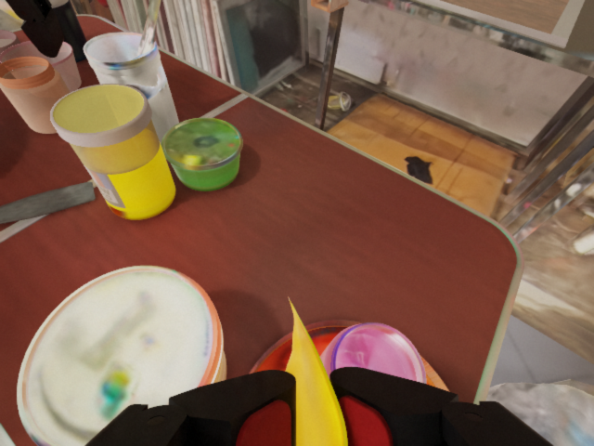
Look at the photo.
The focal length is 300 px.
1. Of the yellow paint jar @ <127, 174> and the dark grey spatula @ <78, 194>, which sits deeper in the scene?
dark grey spatula
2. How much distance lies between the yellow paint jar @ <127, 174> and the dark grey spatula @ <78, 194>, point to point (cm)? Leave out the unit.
15
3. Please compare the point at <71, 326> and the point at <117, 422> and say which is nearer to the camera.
point at <117, 422>
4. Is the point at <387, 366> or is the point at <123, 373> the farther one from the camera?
point at <387, 366>
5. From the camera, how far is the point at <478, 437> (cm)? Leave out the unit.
10
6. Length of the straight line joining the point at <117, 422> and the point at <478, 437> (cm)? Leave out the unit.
13
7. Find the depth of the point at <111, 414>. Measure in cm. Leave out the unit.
20
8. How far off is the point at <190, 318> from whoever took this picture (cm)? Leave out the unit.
24
